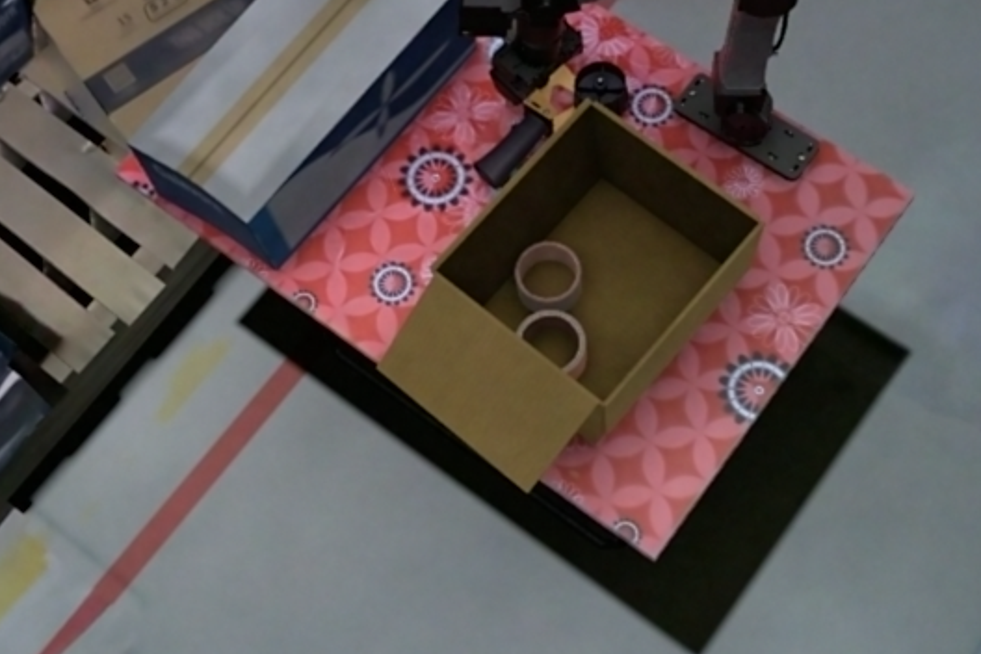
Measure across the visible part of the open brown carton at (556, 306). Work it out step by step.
Actual size ≈ 43.4 cm
Edge pixels: (451, 429), (681, 160)
Size in pixels = √((681 - 451)² + (429 - 160)²) = 354 px
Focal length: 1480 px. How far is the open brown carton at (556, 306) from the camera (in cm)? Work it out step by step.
Depth = focal length · actual size / size in pixels = 1480 · 43.4 / 354 = 181.4 cm
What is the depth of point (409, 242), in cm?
201.4
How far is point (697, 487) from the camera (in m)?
1.846
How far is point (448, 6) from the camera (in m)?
1.958
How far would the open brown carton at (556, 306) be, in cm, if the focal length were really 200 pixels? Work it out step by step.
Depth = focal length · actual size / size in pixels = 200 · 43.4 / 354 = 24.5 cm
